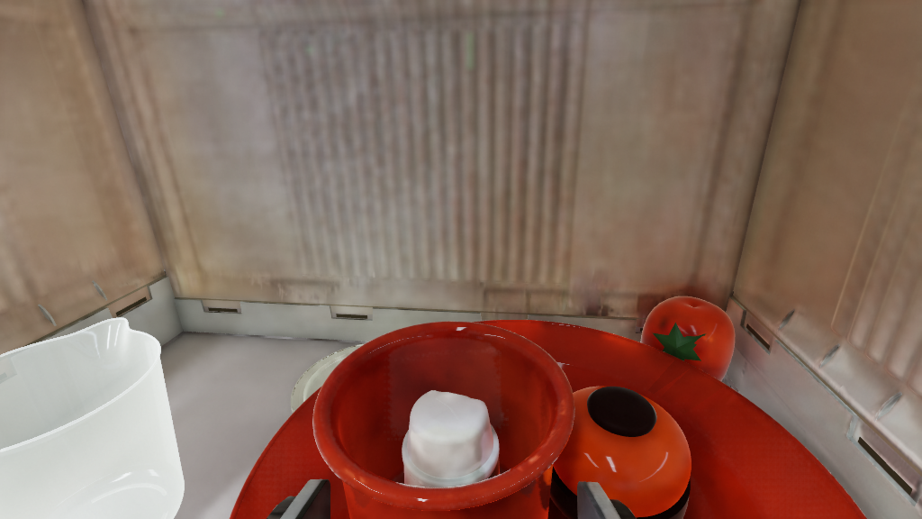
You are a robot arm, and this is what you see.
<question>Must the jaws be moved left so they line up with the spot at pixel (917,235)?</question>
<answer>No</answer>
<question>Must the jaws be moved left so they line up with the spot at pixel (182,380)?</question>
<answer>Yes</answer>
<question>Must the jaws be moved left so they line up with the spot at pixel (520,267)?</question>
<answer>No</answer>
<question>In the wrist-mounted camera's frame, is an up or a down shift needed to point at the spot at pixel (917,235)?</question>
<answer>Up</answer>
<question>How deep is the spot at pixel (520,267) relative to the fingertips, in the gripper's pointing direction in meters? A rough figure will do.</question>
<answer>About 0.16 m</answer>
